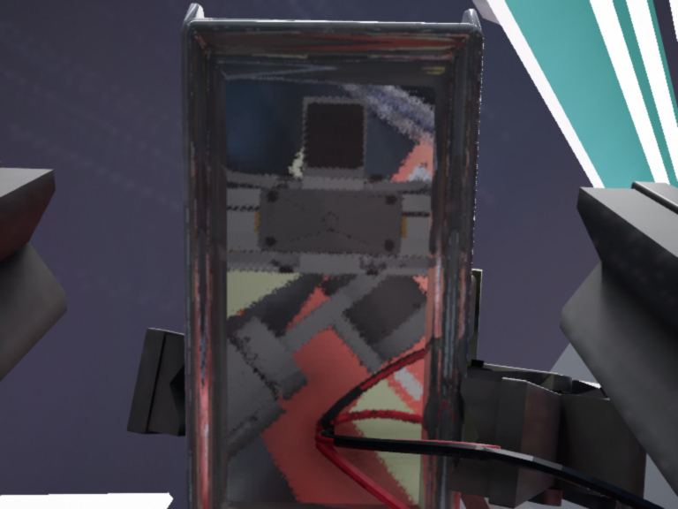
How far are the black wire at (580, 481) and the spot at pixel (621, 301) from each other? Report lengths in centimeters. Round it.
It comes to 3 cm.
What distance is the black wire at (580, 481) from the camera at? Report lengths in centimeters. Round it.
It's about 11 cm away.
Which is closest to the camera between the spot at pixel (594, 189) and the spot at pixel (441, 265)?
The spot at pixel (594, 189), I think.
What's the camera depth reading for the spot at pixel (238, 37)? Report lengths in centimeters. Round it.
The camera is 13 cm from the spot at pixel (238, 37).
How far does the camera sit from the spot at pixel (29, 173)? Report lengths in centimeters. Round it.
Close to 9 cm.
